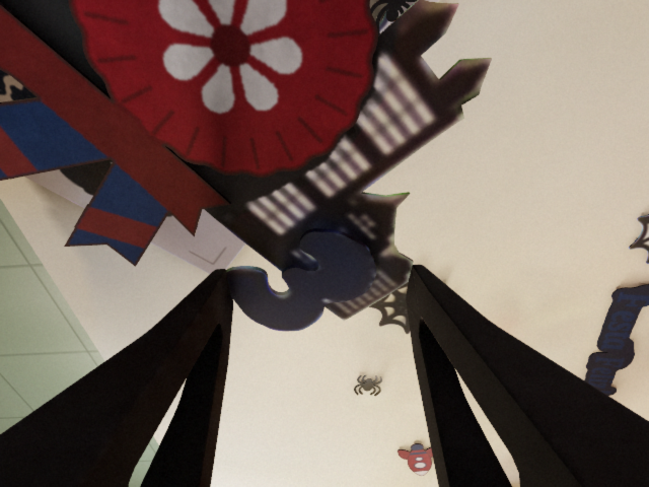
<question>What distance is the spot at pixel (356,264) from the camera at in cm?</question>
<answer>Roughly 10.6 centimeters.</answer>
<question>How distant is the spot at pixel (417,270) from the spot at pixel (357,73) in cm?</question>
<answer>Roughly 5.1 centimeters.</answer>
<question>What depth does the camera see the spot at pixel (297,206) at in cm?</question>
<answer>Roughly 9.7 centimeters.</answer>
